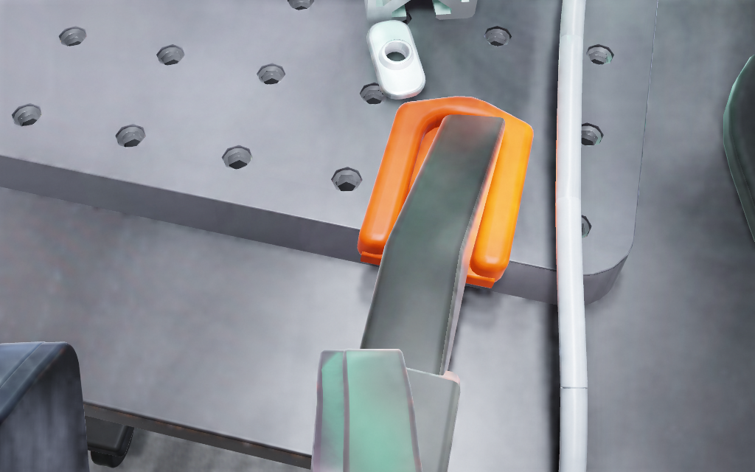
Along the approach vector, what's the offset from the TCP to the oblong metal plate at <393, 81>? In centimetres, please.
13.3 centimetres
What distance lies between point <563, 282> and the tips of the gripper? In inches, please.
4.0 inches
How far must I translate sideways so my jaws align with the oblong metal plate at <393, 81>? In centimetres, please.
right 1.9 centimetres
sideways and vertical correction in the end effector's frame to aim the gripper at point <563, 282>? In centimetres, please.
right 5.1 centimetres; down 1.6 centimetres
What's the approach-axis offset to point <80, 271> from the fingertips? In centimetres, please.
11.1 centimetres
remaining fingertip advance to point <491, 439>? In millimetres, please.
84 millimetres
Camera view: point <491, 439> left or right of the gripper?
right
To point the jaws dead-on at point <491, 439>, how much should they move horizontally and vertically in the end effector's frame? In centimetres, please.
right 3.8 centimetres; down 4.9 centimetres
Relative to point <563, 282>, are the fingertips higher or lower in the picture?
lower
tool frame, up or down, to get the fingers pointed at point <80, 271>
down
